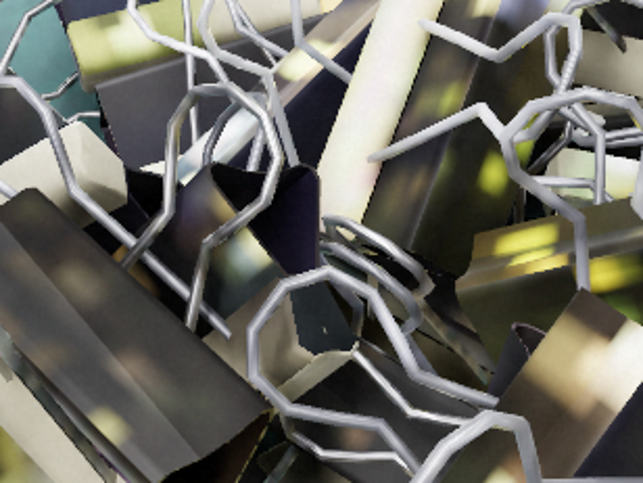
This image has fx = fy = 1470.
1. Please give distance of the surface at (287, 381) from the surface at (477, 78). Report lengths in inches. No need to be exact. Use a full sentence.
As the crow flies, the surface at (287, 381) to the surface at (477, 78) is 2 inches.
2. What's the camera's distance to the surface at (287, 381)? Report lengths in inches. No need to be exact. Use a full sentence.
Seen from the camera, the surface at (287, 381) lies at a depth of 6 inches.
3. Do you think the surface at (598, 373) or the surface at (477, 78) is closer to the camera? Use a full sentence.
Between the surface at (598, 373) and the surface at (477, 78), the one closer to the camera is the surface at (598, 373).
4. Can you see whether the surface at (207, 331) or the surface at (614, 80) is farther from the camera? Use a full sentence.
Of the two, the surface at (207, 331) and the surface at (614, 80), the farther is the surface at (614, 80).
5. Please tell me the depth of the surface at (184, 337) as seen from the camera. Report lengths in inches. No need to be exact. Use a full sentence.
In camera coordinates, the surface at (184, 337) has a depth of 6 inches.
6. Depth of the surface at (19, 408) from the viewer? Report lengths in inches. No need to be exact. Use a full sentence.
The depth of the surface at (19, 408) is 7 inches.
